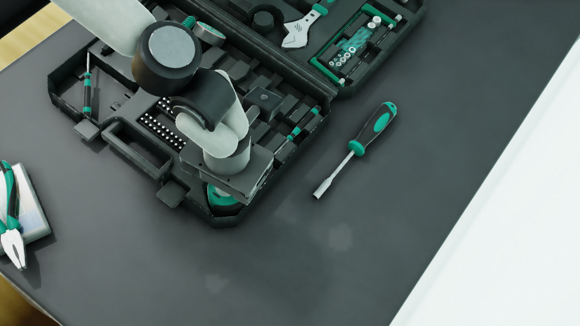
I want to know how far the green handled combination pliers seen at (11, 235) is from the camera. 75.0 cm
I want to know how far the large green black screwdriver seen at (388, 110) is from the camera. 89.8 cm
I want to know how far the small precision screwdriver seen at (303, 124) is from the camera. 86.7 cm
I want to know how far the spot at (391, 7) is from the camera. 98.8 cm
I want to know how far the spot at (244, 110) is from the camera. 74.8 cm
